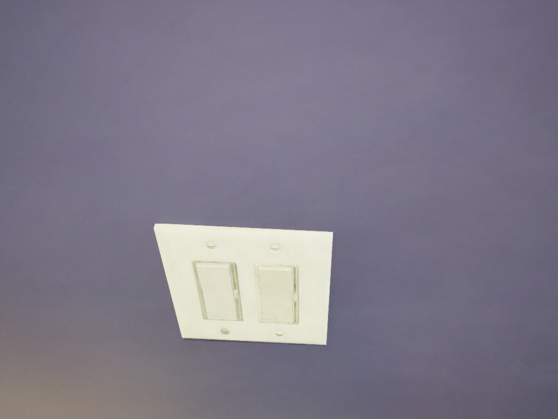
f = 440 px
What's the camera's distance to the spot at pixel <290, 319>?
[a] 10 centimeters [b] 18 centimeters [c] 35 centimeters
Answer: c
What's the camera's distance to the switch plate at <223, 244>?
[a] 9 centimeters [b] 57 centimeters [c] 31 centimeters [d] 17 centimeters
Answer: c
What's the camera's distance to the spot at pixel <246, 297>?
[a] 34 centimeters [b] 160 centimeters [c] 74 centimeters [d] 344 centimeters
Answer: a
What's the camera's distance to the spot at pixel <278, 268>?
[a] 65 centimeters [b] 32 centimeters
Answer: b
